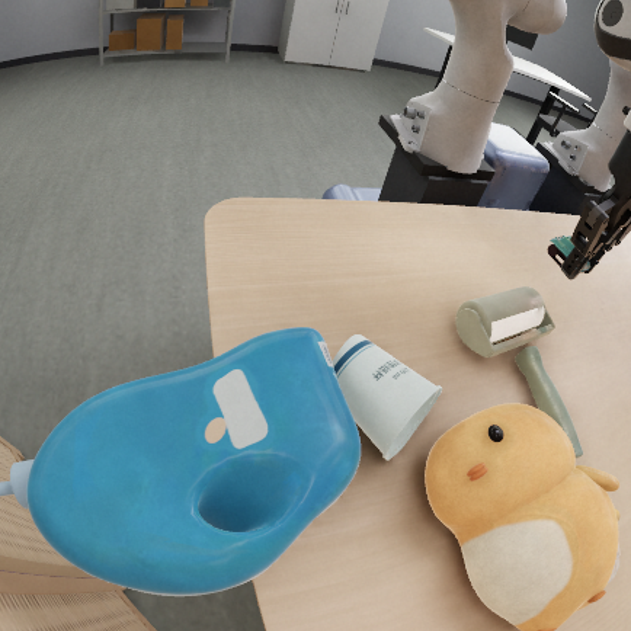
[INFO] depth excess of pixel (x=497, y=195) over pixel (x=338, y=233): 0.314m
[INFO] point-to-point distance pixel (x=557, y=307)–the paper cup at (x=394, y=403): 0.348m
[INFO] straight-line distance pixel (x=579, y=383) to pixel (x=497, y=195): 0.549m
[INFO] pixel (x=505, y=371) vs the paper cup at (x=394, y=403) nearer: the paper cup at (x=394, y=403)
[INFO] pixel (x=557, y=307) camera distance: 0.465m
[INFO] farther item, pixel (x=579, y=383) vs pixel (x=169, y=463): pixel (x=579, y=383)
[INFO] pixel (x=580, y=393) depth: 0.379m
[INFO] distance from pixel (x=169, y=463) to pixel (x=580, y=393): 0.434m
